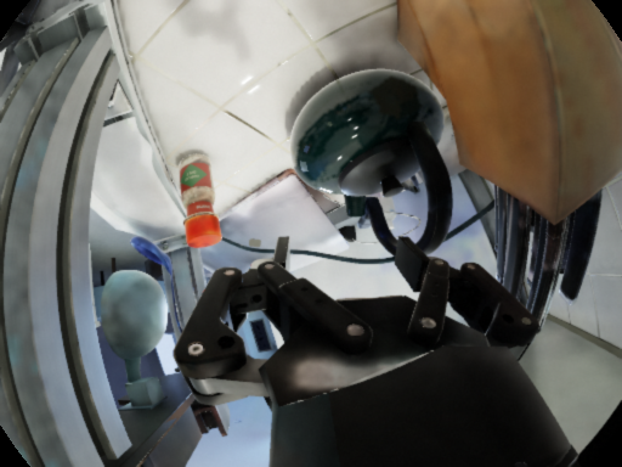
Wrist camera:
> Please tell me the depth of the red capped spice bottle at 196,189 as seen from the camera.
Looks like 27.1 cm.
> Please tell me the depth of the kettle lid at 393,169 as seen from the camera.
Looks like 26.6 cm.
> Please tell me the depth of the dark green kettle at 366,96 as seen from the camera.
Looks like 20.3 cm.
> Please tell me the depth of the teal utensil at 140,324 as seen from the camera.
Looks like 12.9 cm.
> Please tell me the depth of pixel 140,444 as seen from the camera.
Looks like 6.2 cm.
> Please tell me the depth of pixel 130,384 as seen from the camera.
Looks like 12.0 cm.
